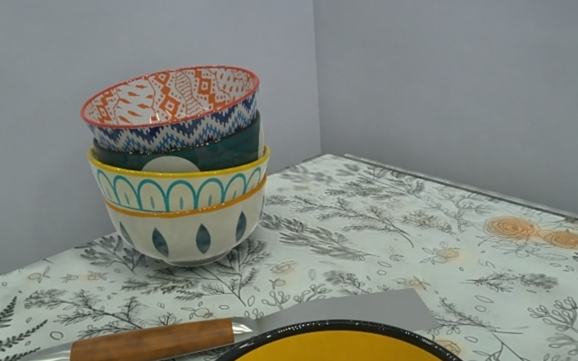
**I'm trying to tell which is farther from the camera, the yellow rimmed bowl @ (x=188, y=195) or the surface at (x=403, y=354).
Options: the yellow rimmed bowl @ (x=188, y=195) | the surface at (x=403, y=354)**
the yellow rimmed bowl @ (x=188, y=195)

**i need the depth for the white bowl @ (x=229, y=222)
Options: 6.1 inches | 14.6 inches | 9.5 inches**
14.6 inches

**How far away from the viewer does the surface at (x=239, y=269) sit?
Options: 7.6 inches | 32.0 inches | 3.7 inches | 15.6 inches**
15.6 inches

**Say how far the metal spatula @ (x=96, y=359) is from the white bowl @ (x=229, y=222).
Options: 18.6 inches | 9.2 inches | 4.6 inches**
4.6 inches

**How far from the camera would you say the metal spatula @ (x=96, y=359) is?
Options: 11.7 inches | 3.0 inches | 1.5 inches | 5.9 inches**
11.7 inches

**Using depth, how far is the dark teal bowl @ (x=217, y=153) from the yellow rimmed bowl @ (x=188, y=195)?
Options: 2.3 inches | 1.2 inches**
1.2 inches

**Find the depth of the surface at (x=110, y=55).
Options: 19.2 inches | 38.9 inches**
19.2 inches

**What is the depth value of the dark teal bowl @ (x=217, y=153)?
Options: 89.3 inches | 25.7 inches | 47.9 inches | 13.8 inches**
13.8 inches

